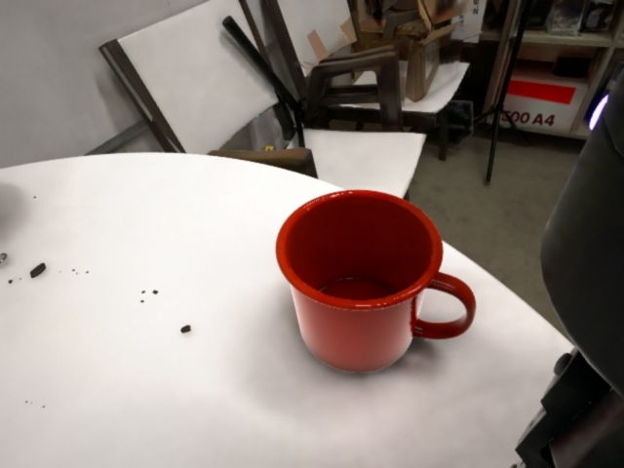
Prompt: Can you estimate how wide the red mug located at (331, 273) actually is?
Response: 88 millimetres

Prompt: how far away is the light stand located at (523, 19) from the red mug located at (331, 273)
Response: 1450 millimetres

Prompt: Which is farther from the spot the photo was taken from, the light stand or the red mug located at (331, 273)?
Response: the light stand

